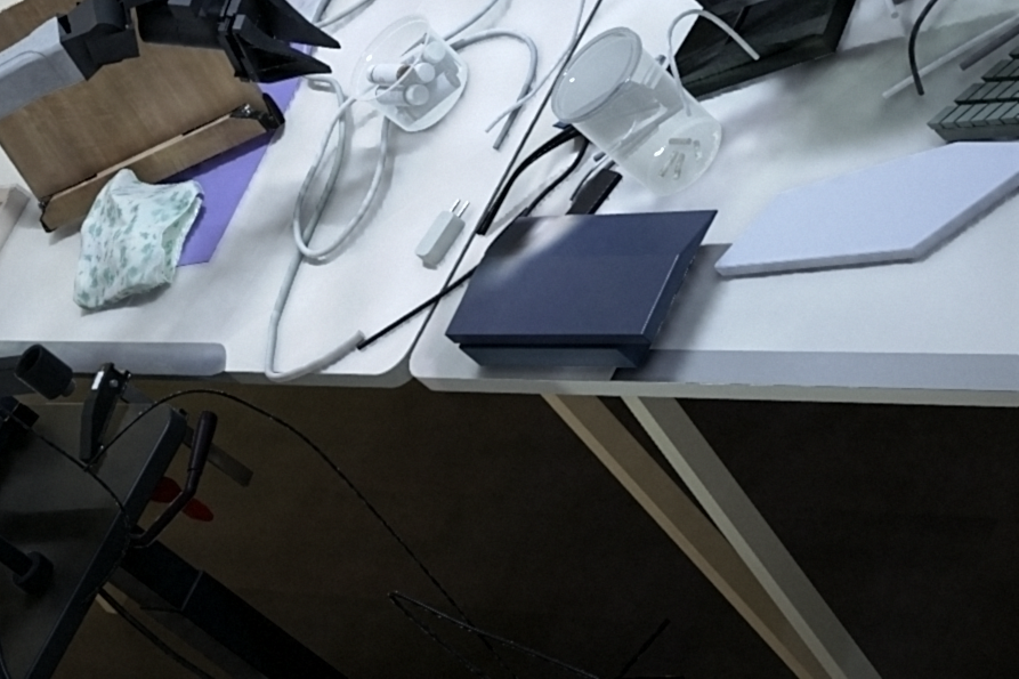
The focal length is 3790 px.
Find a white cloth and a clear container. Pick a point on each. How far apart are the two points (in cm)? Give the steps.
White cloth: pixel (112, 234), depth ≈ 435.7 cm
Clear container: pixel (638, 118), depth ≈ 358.0 cm
Gap across the image ≈ 57.9 cm
Depth gap = 435.7 - 358.0 = 77.7 cm
Distance = √(gap across the image² + depth gap²) = √(57.9² + 77.7²) = 96.9 cm
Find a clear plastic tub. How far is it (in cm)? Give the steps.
Pixel: (427, 85)
Opposite edges: (376, 109), (444, 41)
Span in pixels = √((444 - 376)² + (109 - 41)²) = 96 px
Actual span ≈ 10.3 cm
Depth = focal length · actual span / span in pixels = 3790 · 10.3 / 96 = 406.6 cm
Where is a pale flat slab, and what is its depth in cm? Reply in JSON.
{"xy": [860, 205], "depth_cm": 338.5}
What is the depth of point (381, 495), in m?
5.111
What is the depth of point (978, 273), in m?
3.227
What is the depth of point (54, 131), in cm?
448.7
